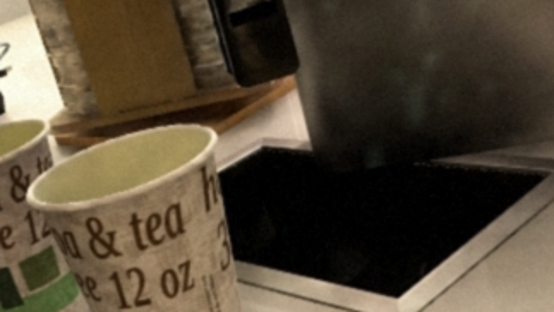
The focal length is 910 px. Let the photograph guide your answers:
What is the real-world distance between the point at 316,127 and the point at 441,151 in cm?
8.5

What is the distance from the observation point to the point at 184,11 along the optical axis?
0.787 metres

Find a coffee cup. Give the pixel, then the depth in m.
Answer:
(150, 258), 0.377 m

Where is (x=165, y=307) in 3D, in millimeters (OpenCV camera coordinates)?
(-48, 65, 388)

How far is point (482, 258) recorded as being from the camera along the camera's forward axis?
18.66 inches

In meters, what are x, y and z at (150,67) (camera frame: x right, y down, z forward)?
(-0.112, -0.078, 0.798)

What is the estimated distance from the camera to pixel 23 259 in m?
0.486

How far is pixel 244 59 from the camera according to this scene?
29.5 centimetres

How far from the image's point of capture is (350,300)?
0.465 meters

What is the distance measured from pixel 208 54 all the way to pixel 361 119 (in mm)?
230

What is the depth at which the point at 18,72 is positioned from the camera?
4.509 feet

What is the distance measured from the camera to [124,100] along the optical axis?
0.813 m

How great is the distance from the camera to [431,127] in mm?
602
